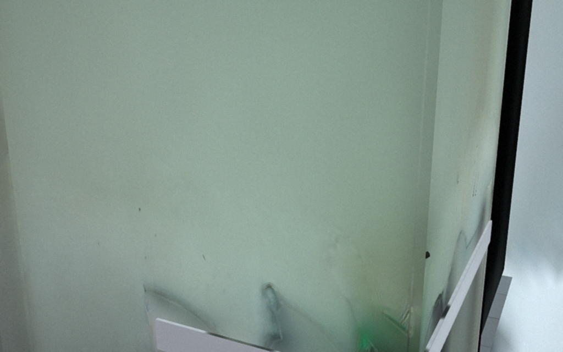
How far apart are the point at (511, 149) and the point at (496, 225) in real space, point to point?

0.45 m

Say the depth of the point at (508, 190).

3.31 m

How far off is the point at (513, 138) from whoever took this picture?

3.20 m

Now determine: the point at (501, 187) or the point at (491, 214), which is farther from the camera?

the point at (501, 187)

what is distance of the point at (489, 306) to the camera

3.11 m

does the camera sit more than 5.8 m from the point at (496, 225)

no

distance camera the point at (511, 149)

3.14 m

